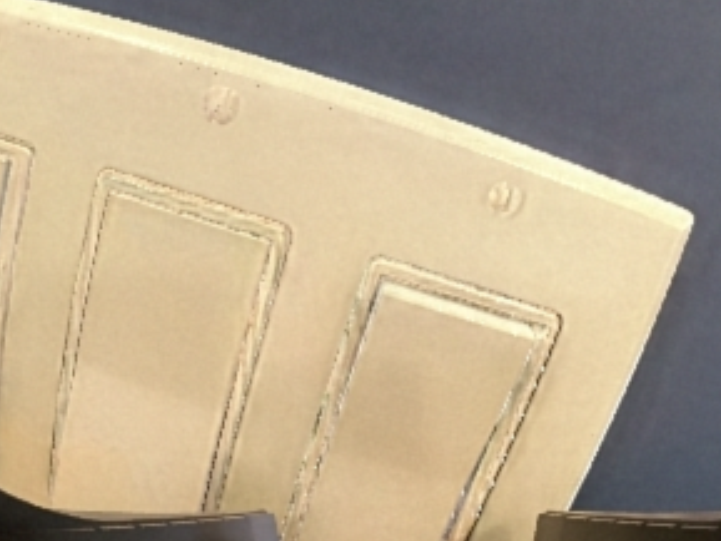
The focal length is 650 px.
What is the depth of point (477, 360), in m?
0.100
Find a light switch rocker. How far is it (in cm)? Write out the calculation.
Pixel: (358, 514)
Opposite edges: (334, 426), (471, 471)
Size in the image = sqrt((471 - 334)^2 + (471 - 426)^2) = 144 px
True size: about 2.5 cm
Distance = focal length * true size / size in the image = 650 * 2.5 / 144 = 11.3 cm
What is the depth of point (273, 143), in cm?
9.6
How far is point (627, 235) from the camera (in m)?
0.102
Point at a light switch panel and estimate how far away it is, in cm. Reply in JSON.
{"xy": [367, 195], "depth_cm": 9.8}
